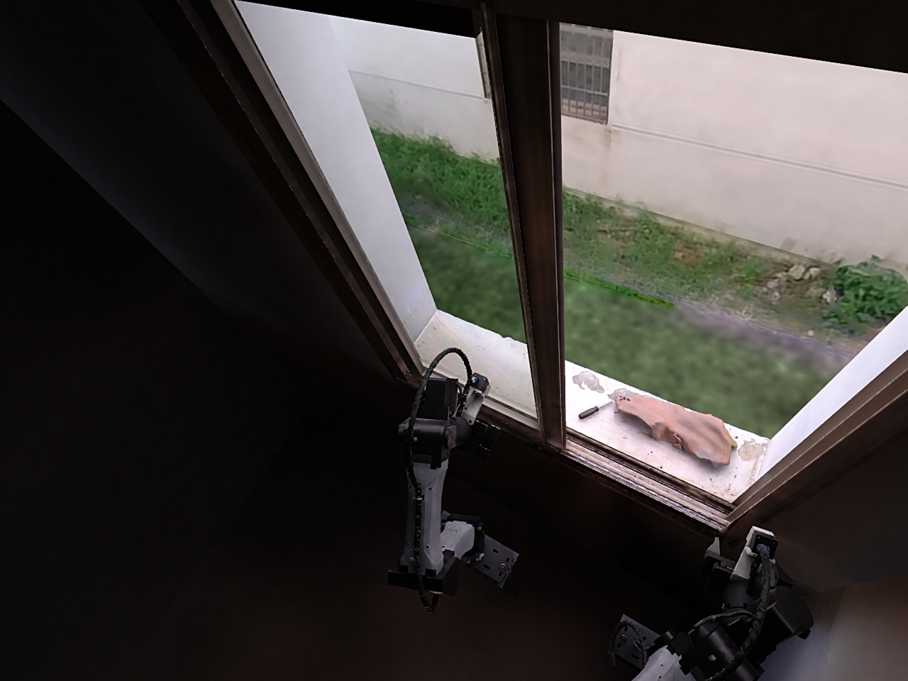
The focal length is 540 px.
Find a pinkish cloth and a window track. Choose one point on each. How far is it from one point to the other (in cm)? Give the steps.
Pinkish cloth: pixel (683, 427), depth ≈ 128.6 cm
Window track: pixel (694, 511), depth ≈ 118.9 cm
Offset across the image ≈ 17.0 cm
Depth offset = 128.6 − 118.9 = 9.7 cm
Distance = √(offset across the image² + depth offset²) = √(17.0² + 9.7²) = 19.6 cm
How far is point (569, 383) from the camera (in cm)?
144.3
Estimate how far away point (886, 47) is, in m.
0.303
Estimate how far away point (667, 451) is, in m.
1.303
